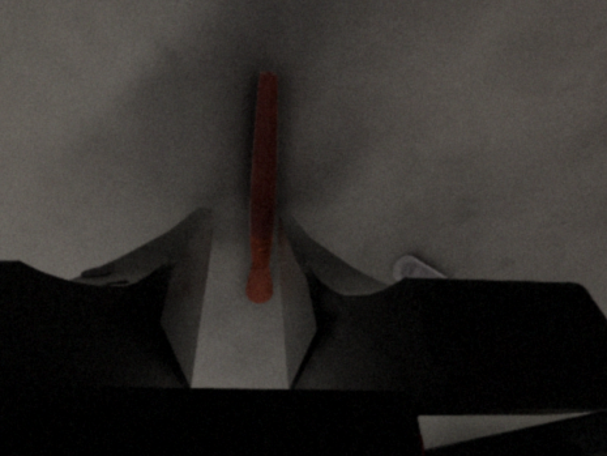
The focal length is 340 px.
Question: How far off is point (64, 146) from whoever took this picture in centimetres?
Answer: ~13.5 centimetres

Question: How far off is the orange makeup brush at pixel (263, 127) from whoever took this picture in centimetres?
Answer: ~12.7 centimetres

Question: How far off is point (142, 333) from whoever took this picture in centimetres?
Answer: ~6.8 centimetres

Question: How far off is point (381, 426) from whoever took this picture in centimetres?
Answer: ~2.7 centimetres

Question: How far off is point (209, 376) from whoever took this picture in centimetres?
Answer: ~25.0 centimetres

